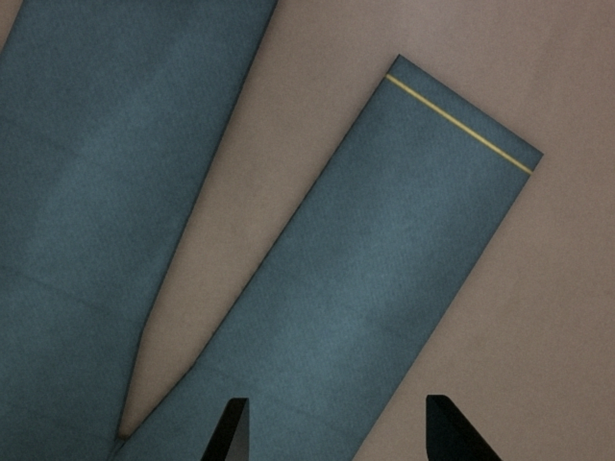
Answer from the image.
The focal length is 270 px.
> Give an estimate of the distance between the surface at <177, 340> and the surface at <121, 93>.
~15.8 centimeters
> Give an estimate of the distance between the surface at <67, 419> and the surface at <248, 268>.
~15.4 centimeters
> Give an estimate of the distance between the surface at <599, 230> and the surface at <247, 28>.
~28.0 centimeters
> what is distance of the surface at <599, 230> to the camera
~20.1 centimeters
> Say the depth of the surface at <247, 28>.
~16.2 centimeters
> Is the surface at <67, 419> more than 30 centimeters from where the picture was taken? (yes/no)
No
